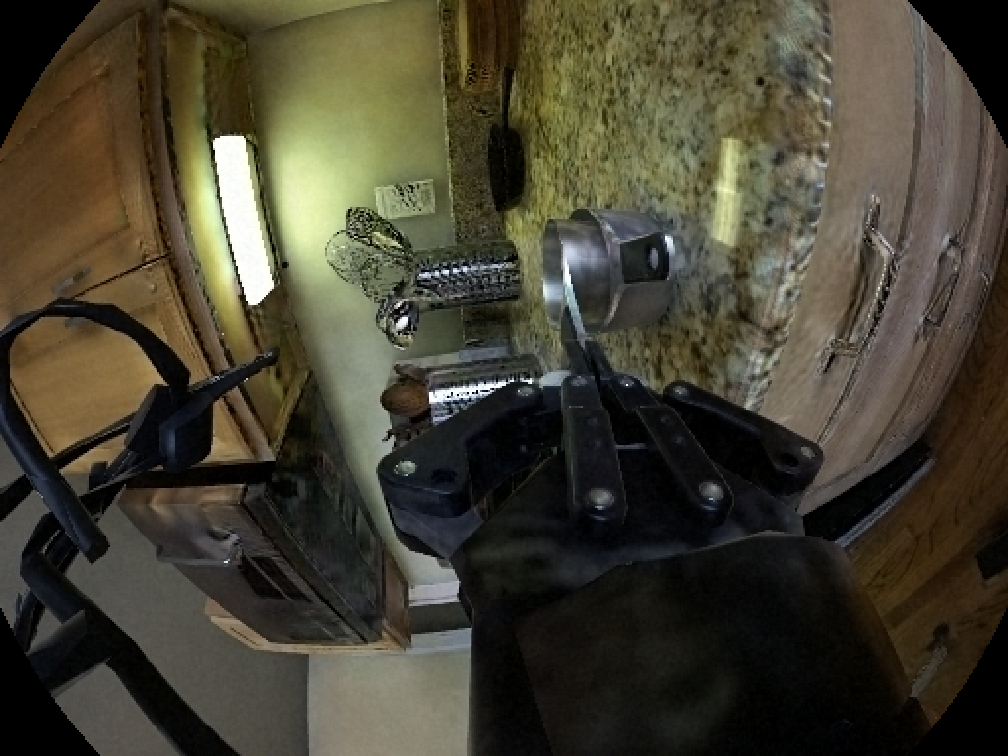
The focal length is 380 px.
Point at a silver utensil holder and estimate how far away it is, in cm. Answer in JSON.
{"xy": [428, 300], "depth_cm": 63.2}
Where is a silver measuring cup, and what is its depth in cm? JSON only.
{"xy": [587, 304], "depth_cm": 21.0}
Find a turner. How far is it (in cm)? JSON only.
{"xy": [357, 217], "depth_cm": 57.8}
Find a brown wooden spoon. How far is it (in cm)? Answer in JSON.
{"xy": [392, 398], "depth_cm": 62.6}
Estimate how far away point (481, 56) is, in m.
0.40
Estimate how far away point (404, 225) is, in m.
0.70
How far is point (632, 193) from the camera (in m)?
0.24
